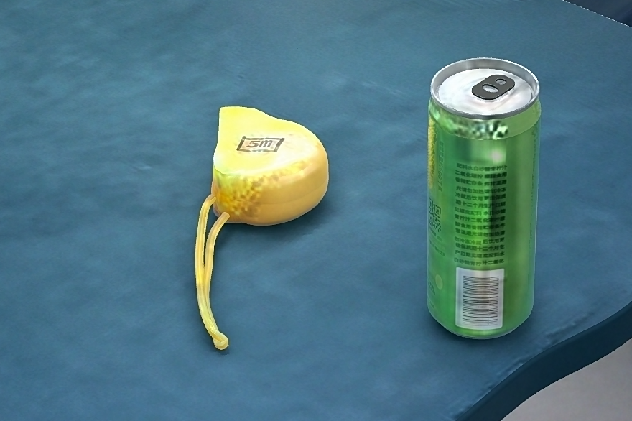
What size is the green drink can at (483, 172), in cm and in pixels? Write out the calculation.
True size ≈ 15.3 cm
Edges: (482, 339), (484, 58)
Size in the image = sqrt((484 - 482)^2 + (339 - 58)^2) = 281 px
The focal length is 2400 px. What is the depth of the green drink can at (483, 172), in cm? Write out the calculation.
Distance = focal length * true size / size in the image = 2400 * 15.3 / 281 = 130.7 cm
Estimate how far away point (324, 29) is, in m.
1.572
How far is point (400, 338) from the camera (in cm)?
130.5
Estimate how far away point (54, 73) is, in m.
1.538
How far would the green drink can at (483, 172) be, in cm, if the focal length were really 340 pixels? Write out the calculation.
Distance = focal length * true size / size in the image = 340 * 15.3 / 281 = 18.5 cm
